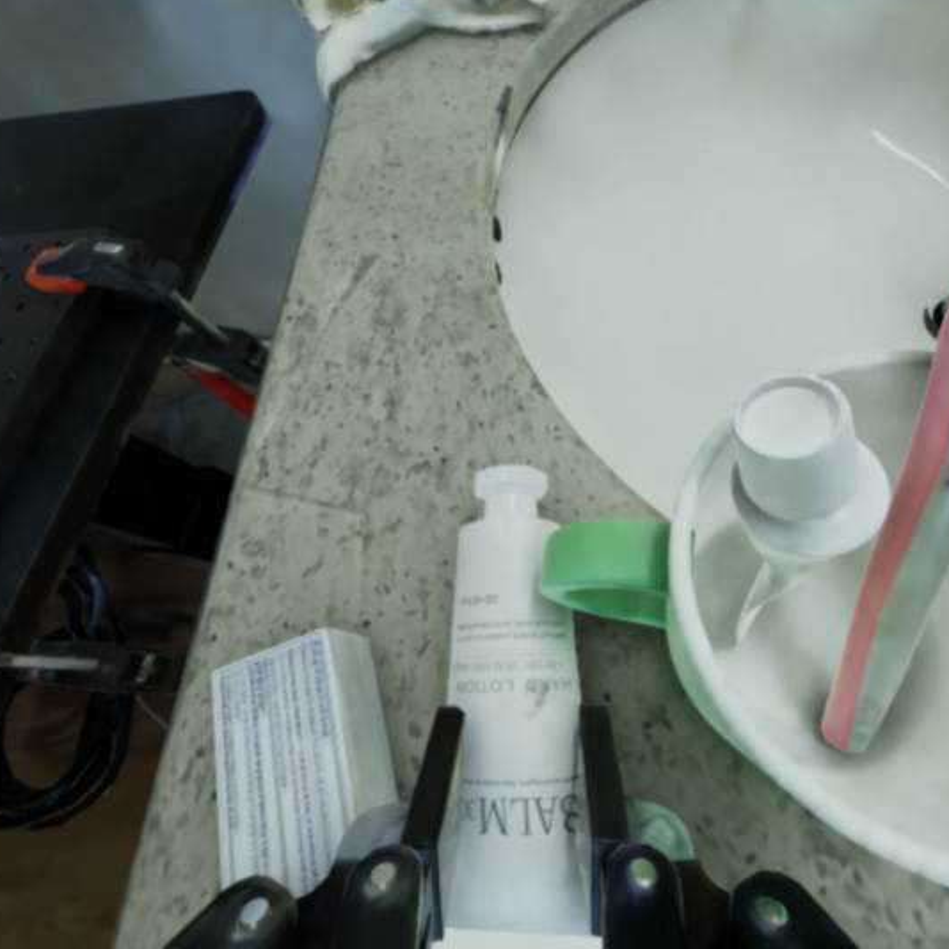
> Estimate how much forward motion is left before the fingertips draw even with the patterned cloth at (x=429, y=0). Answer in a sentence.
The remaining forward travel before the fingers are even with the patterned cloth is 23.6 centimeters.
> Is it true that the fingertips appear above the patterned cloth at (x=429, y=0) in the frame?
No.
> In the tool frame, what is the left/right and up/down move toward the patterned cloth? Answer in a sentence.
In the plane normal to the approach direction, the tool must move to align with the patterned cloth by 6.2 centimeters left and 29.2 centimeters up.
